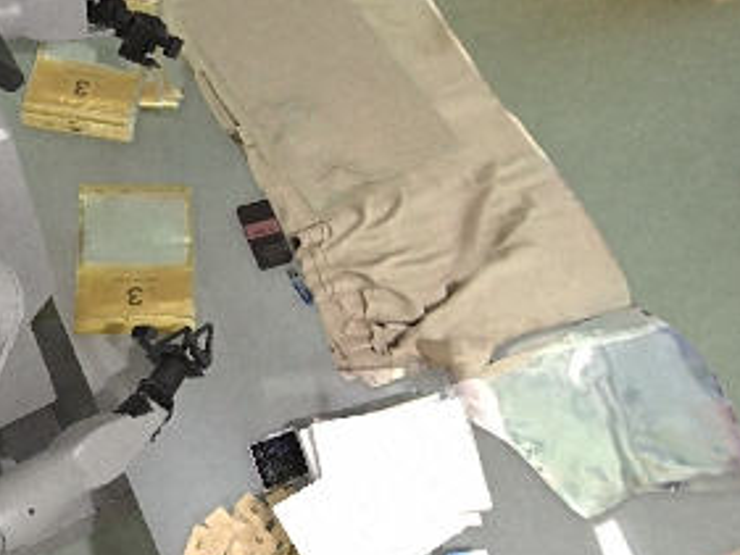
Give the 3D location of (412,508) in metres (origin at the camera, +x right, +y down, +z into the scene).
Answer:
(0.074, 0.413, 1.552)

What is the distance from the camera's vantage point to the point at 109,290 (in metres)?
1.760

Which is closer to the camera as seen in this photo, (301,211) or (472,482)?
(472,482)

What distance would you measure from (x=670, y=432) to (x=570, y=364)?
0.247m

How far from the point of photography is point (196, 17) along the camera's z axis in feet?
7.010

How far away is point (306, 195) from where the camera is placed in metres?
1.948

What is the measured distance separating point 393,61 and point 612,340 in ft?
2.827

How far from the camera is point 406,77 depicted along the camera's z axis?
216.6cm

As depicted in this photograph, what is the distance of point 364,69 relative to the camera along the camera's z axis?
84.68 inches

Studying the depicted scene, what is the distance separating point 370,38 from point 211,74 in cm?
41.6

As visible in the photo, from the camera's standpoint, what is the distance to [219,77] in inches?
82.02

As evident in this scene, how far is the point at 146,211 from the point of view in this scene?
1.873 metres

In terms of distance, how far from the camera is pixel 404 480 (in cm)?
157.4

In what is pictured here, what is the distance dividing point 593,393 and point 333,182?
0.727 metres

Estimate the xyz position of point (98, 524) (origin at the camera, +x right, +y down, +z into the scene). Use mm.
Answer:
(-668, 608, 2102)
